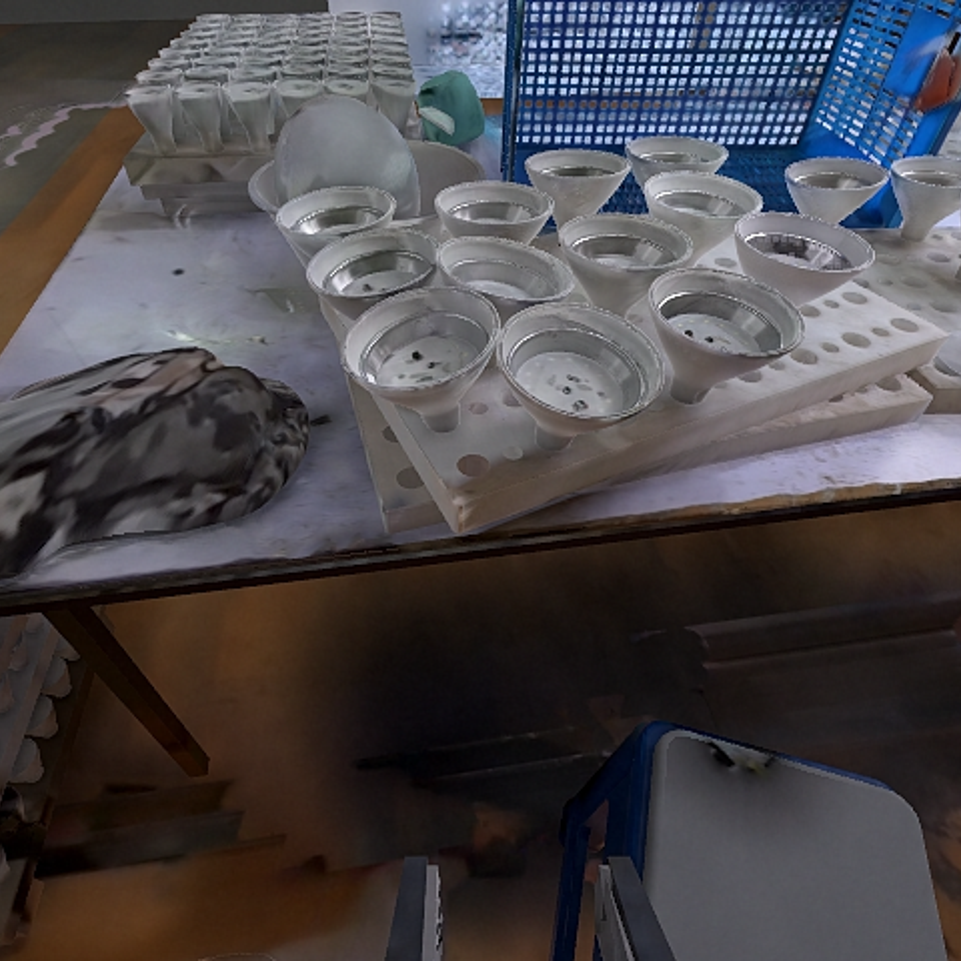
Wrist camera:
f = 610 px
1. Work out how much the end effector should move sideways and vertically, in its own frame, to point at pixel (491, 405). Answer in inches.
right 0.7 inches, up 2.6 inches
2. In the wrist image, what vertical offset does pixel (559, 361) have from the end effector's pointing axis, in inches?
up 4.0 inches
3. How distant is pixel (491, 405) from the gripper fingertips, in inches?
17.0 inches
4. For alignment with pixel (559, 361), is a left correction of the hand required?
no
